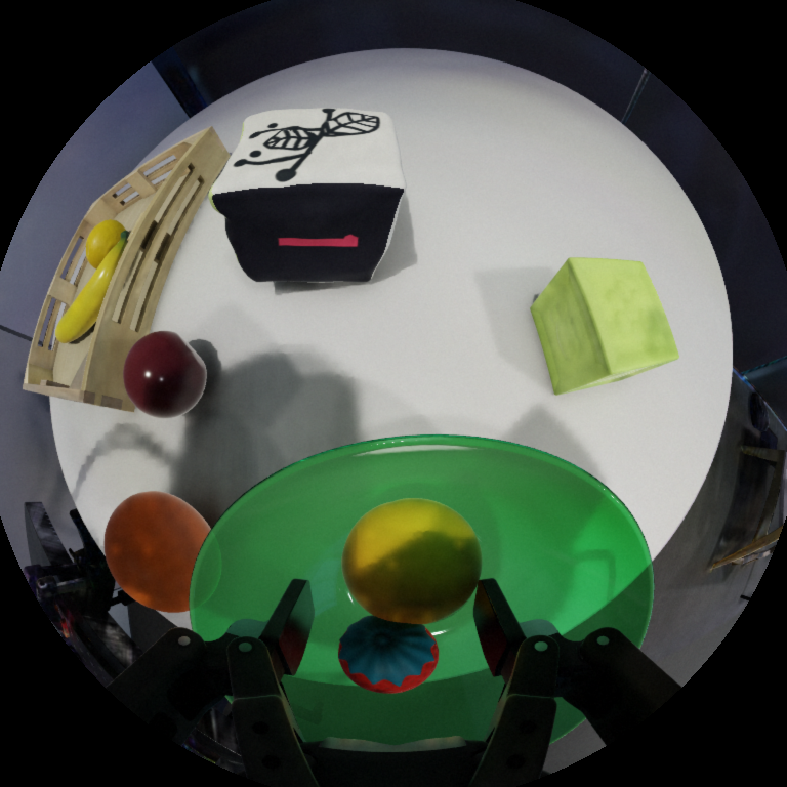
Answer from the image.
my fingertips and the dark plum located at (x=170, y=365): how far apart (mm)?
155mm
If I want the jaws centered on the crate located at (x=129, y=312) vertically in the wrist view, how far up or down do I go (mm)?
Up: 147mm
Side offset from my fingertips to the crate located at (x=129, y=312) (mm)?
Left: 205mm
To get the tool pointing straight at point (x=641, y=451), which way do I go and by how much (mm)?
Right: 158mm and up: 47mm
Need to align with point (x=652, y=258): what's my horizontal and vertical correction (mm)?
Right: 223mm and up: 200mm
